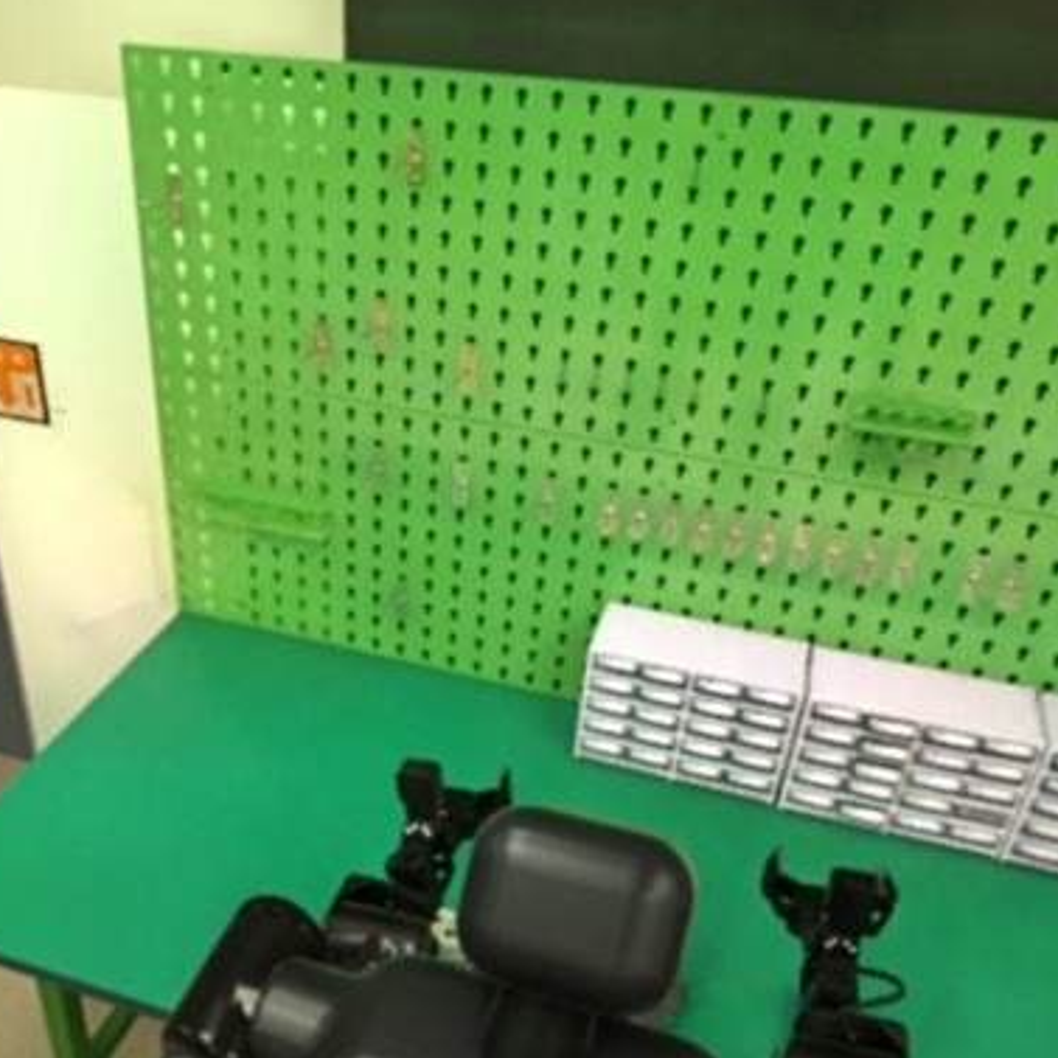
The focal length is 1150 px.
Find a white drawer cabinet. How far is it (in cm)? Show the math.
Pixel: (924, 784)
Endpoints: (895, 832), (932, 670)
Apparent span = sqrt((932 - 895)^2 + (832 - 670)^2) = 166 px
Real span ≈ 26.0 cm
Distance from the camera = focal length * real span / apparent span = 1150 * 26.0 / 166 = 180.1 cm
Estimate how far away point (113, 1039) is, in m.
2.23
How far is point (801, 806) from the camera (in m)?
1.84
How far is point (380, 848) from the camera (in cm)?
174.7
